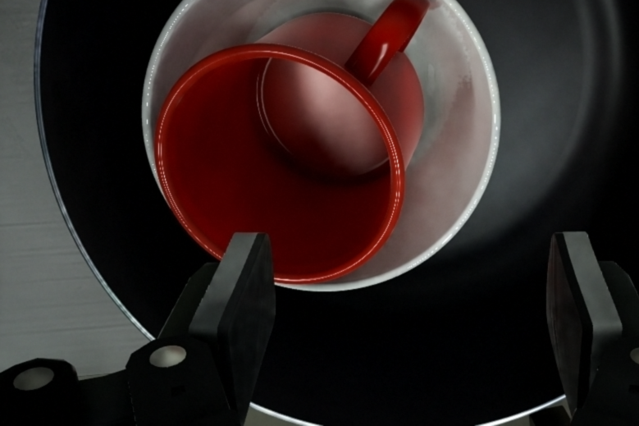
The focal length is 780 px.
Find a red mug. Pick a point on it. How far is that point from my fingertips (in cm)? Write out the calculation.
Where the fingertips would meet: pixel (410, 259), depth ≈ 16.9 cm
Red mug: pixel (235, 148), depth ≈ 33.1 cm
Forward = object depth - fingertip depth = 33.1 - 16.9 = 16.2 cm
Right of the fingertips ≈ -7.6 cm
Down from the fingertips ≈ -3.2 cm
Total distance = √(forward² + right² + down²) = √(16.2² + (-7.6)² + (-3.2)²) = 18.2 cm
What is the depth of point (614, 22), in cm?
35.9
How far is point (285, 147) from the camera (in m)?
0.358
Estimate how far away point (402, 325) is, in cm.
37.1
